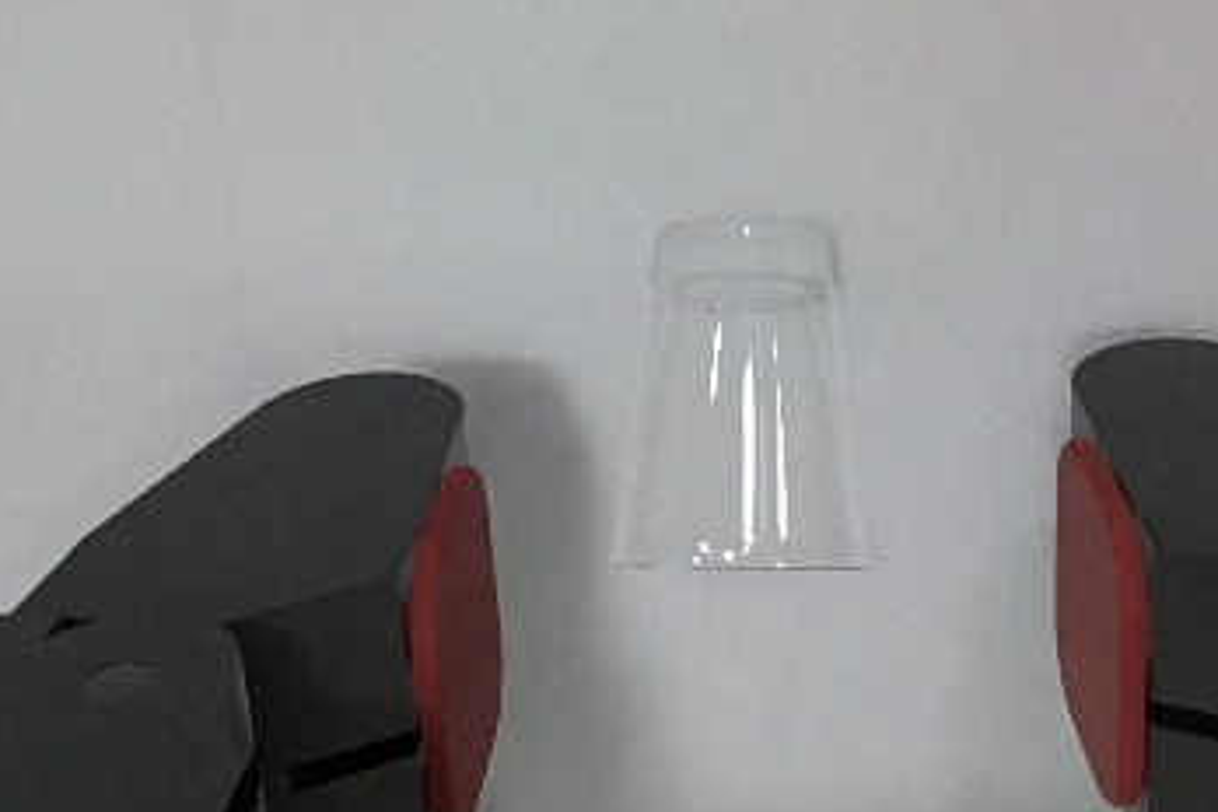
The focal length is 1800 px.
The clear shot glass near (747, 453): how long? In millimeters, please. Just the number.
44

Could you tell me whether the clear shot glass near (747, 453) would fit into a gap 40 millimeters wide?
yep

